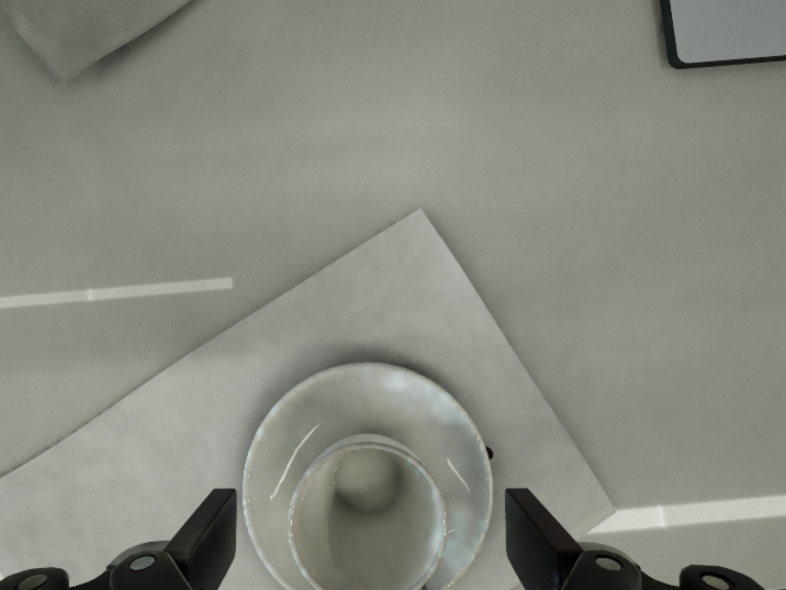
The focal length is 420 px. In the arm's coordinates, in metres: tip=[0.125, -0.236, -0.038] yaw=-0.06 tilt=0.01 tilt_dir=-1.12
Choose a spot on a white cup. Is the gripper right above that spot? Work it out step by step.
White cup: pixel (395, 537)
Going straight down, the gripper lands at: (368, 443)
Gap right in the image ≈ 0.012 m
Gap up in the image ≈ -0.037 m
Image right, in the arm's axes = (cos(yaw), sin(yaw)) = (cos(-0.06), sin(-0.06)) = (0.998, -0.060)
Image up, in the arm's axes = (-sin(yaw), cos(yaw)) = (0.060, 0.998)
Move = gap right × image right + gap up × image up = 0.012 × (0.998, -0.060) + (-0.037) × (0.060, 0.998) = (0.010, -0.038) m
Goal = tip + move = (0.125, -0.236) + (0.010, -0.038) = (0.135, -0.274) m
Length of the move = √(0.010² + (-0.038)²) = 0.039 m
Lined up (within 0.02 m)? 0.039 ≥ 0.02, so no
